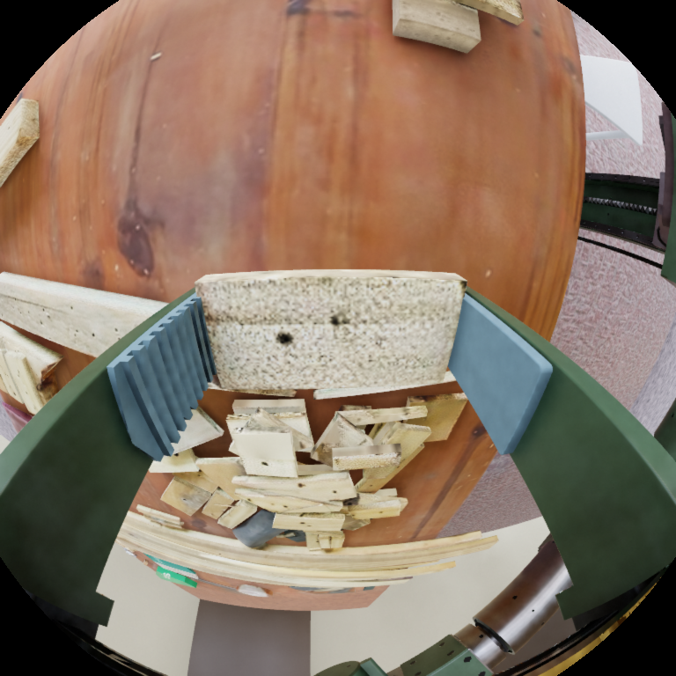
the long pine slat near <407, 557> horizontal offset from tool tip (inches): right: 4.3
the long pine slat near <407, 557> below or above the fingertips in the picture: below
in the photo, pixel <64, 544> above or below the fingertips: below
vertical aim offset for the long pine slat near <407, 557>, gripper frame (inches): down: 16.3
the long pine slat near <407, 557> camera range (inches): 12.8
